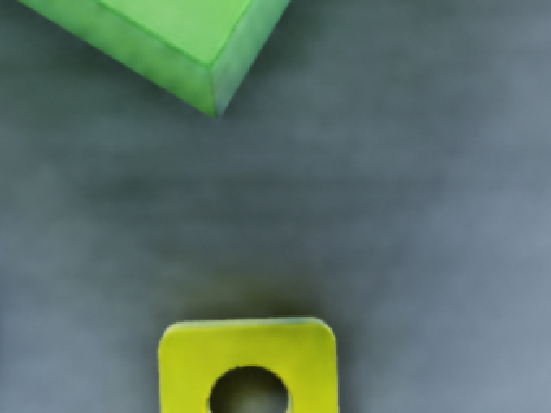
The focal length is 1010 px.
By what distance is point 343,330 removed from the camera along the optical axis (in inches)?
6.12

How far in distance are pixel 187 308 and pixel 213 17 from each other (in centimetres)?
7.1

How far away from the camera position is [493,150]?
15.6 centimetres

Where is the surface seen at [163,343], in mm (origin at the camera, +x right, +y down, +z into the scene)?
(-16, 20, 146)

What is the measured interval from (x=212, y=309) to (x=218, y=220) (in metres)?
0.014

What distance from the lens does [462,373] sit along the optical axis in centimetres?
15.6

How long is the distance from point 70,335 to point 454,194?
0.063 m

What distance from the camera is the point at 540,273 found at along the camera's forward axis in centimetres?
15.7

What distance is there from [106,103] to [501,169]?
62 mm

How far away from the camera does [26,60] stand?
15.3 cm

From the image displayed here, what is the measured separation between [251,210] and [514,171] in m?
0.041

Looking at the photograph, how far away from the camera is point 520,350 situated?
0.514 feet

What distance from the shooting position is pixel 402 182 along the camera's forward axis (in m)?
0.156

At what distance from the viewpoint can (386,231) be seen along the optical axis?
0.510ft

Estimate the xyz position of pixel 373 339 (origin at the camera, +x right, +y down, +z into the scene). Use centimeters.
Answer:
(1.5, 2.1, 15.6)

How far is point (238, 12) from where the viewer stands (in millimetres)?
92

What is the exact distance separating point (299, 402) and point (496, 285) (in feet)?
0.119

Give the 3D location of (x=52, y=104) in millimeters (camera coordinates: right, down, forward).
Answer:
(-34, -15, 153)
